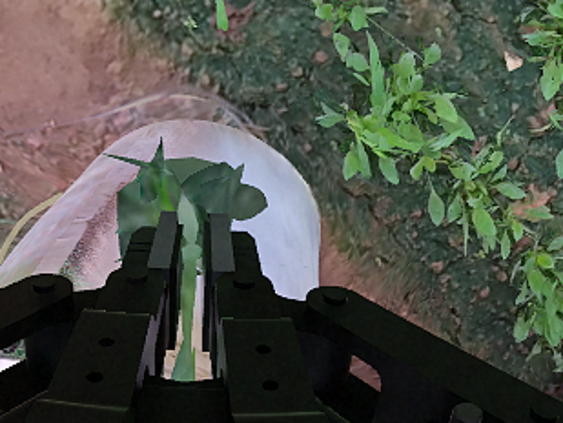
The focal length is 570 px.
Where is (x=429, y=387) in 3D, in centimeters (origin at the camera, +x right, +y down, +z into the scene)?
(2.5, 3.0, 9.2)

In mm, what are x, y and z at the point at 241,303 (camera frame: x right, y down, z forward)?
(-8, 18, 110)

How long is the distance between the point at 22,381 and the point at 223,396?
4.9cm

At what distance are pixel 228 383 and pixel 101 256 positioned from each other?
0.733 ft

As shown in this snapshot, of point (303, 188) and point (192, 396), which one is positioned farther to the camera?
point (303, 188)

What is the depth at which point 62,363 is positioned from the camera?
0.078 m

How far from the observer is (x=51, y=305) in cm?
10.1

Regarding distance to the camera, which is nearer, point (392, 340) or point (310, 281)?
point (392, 340)

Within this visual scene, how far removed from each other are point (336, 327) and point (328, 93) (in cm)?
40.4

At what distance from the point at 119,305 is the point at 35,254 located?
0.219 metres

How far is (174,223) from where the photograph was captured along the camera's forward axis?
5.72 inches

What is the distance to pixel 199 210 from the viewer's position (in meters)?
0.147

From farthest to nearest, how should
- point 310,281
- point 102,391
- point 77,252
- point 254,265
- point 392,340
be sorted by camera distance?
point 310,281 > point 77,252 > point 254,265 > point 392,340 > point 102,391

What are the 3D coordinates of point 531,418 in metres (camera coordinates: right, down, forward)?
(0.040, 0.033, 0.082)

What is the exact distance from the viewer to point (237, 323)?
94mm

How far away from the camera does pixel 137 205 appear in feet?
0.532

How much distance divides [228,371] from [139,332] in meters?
0.017

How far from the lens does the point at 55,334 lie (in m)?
0.105

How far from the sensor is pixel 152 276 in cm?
11.6

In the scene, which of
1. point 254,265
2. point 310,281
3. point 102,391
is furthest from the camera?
point 310,281

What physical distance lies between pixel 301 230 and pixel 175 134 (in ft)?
0.363

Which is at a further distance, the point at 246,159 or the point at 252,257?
the point at 246,159

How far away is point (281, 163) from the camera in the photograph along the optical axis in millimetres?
417
